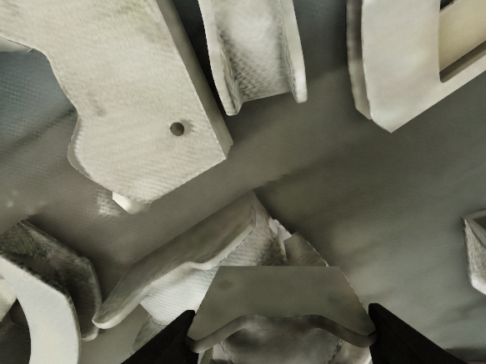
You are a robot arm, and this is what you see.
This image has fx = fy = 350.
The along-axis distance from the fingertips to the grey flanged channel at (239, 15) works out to 45 mm.
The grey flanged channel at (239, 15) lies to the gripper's left.
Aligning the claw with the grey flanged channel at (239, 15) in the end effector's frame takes 15 mm to the left and 92 mm up.
